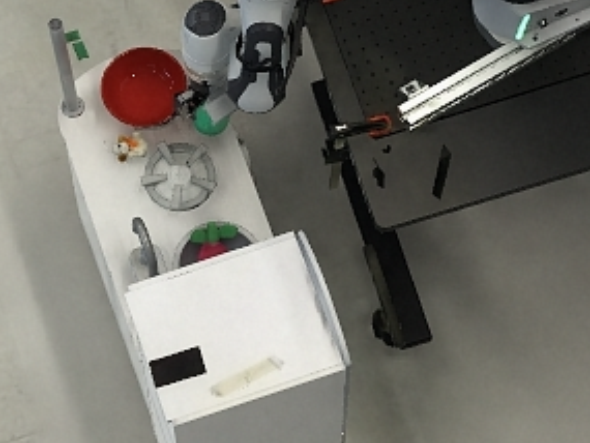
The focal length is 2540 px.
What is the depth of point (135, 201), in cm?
464.9
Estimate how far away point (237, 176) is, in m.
4.647
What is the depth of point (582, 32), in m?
4.330
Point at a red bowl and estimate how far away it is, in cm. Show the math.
Location: (154, 87)
Opposite edges: (124, 122), (160, 50)
Size in pixels = √((160 − 124)² + (122 − 50)²) = 80 px
Physical size ≈ 14.9 cm
Depth = focal length × physical size / size in pixels = 2540 × 14.9 / 80 = 473.1 cm
